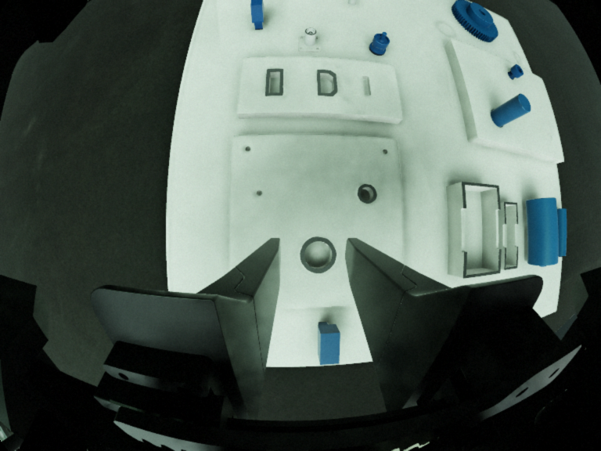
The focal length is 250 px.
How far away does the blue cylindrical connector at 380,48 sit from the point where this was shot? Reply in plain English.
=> The scene depth at the blue cylindrical connector at 380,48 is 16.0 centimeters.
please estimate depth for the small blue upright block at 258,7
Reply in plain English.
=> Along the camera's viewing axis, the small blue upright block at 258,7 is 14.3 centimeters out.
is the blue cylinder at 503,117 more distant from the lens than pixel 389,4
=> No
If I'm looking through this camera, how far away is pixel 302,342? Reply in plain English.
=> The camera is separated from pixel 302,342 by 16.1 centimeters.
